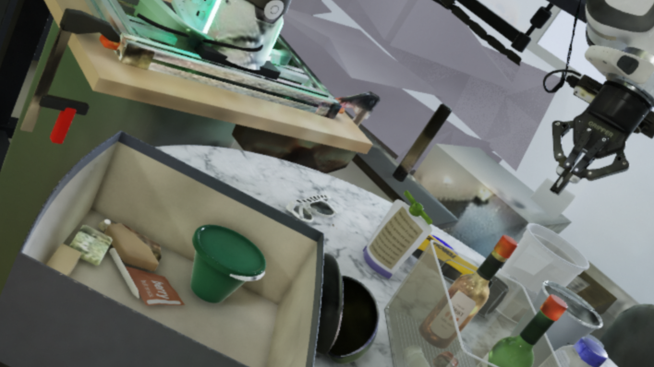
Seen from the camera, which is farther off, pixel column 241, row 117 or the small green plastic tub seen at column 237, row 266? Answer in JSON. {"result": "pixel column 241, row 117"}
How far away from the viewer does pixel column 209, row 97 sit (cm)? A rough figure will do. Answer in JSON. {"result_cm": 128}
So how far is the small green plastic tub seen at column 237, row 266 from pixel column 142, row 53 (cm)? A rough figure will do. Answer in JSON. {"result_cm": 50}
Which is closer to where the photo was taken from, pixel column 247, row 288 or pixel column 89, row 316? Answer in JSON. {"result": "pixel column 89, row 316"}
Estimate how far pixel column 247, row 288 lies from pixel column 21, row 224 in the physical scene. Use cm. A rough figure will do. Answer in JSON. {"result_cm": 90}
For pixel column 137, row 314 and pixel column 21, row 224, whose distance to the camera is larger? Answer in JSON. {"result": "pixel column 21, row 224"}
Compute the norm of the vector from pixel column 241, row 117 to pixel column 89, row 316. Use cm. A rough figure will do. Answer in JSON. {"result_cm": 74}
